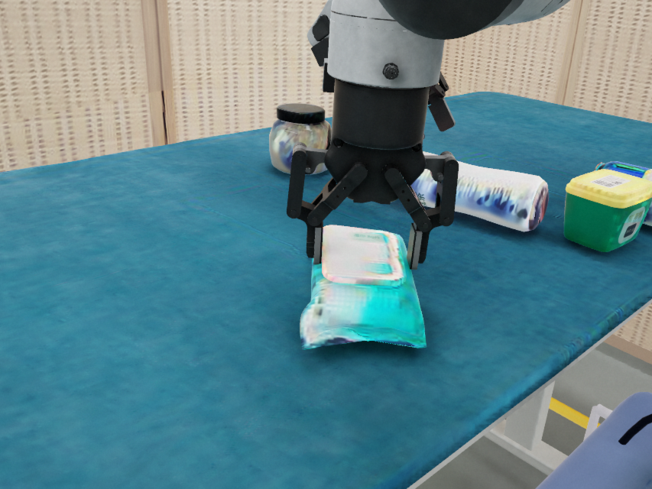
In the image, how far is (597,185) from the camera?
26.64 inches

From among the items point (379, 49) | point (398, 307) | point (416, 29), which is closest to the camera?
point (416, 29)

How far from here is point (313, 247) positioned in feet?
1.79

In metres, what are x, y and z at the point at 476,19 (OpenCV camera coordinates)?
(0.079, -0.119, 0.329)

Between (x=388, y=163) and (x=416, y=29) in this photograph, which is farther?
(x=388, y=163)

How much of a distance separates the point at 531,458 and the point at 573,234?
0.98m

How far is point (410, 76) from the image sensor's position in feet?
1.48

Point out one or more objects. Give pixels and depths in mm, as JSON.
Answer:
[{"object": "yellow lidded container", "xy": [612, 197], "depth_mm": 652}, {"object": "white bottle", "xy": [507, 209], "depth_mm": 705}, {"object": "teal wet wipes pack", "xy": [377, 302], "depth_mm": 496}]

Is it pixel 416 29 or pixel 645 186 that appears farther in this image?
pixel 645 186

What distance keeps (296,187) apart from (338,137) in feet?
0.18

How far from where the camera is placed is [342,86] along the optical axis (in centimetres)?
47.7

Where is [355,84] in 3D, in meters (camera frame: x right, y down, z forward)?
(0.022, -0.120, 0.468)

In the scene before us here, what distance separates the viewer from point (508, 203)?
703mm

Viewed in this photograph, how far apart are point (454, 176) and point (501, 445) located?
123.4 cm

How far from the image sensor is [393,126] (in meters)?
0.47

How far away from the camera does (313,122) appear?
86.7 centimetres

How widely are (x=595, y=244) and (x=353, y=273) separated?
1.058 ft

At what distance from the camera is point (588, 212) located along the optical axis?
676 millimetres
